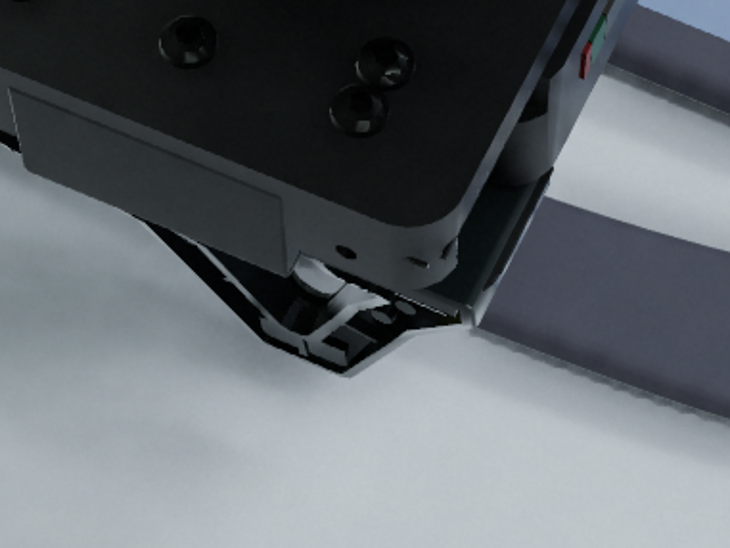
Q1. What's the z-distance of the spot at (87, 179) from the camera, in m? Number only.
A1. 0.331

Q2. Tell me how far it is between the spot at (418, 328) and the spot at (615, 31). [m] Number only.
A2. 0.047

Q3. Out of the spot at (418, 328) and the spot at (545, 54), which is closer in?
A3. spot at (545, 54)

